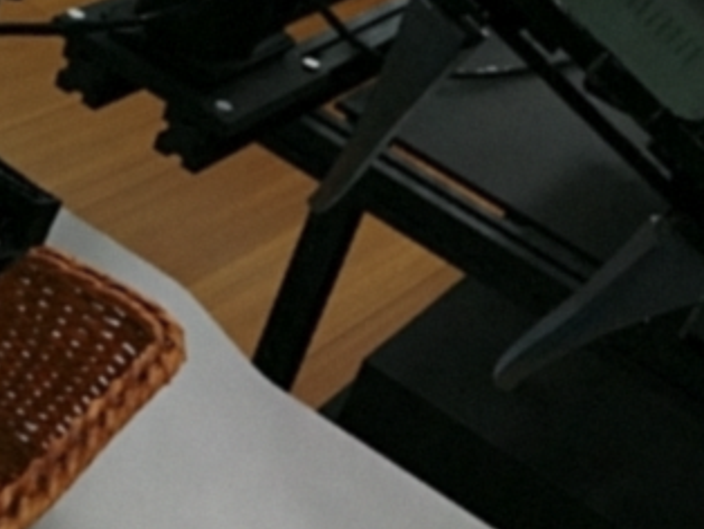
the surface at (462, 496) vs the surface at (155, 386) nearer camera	The surface at (155, 386)
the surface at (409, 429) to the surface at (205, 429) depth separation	465 millimeters
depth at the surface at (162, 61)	851 millimeters
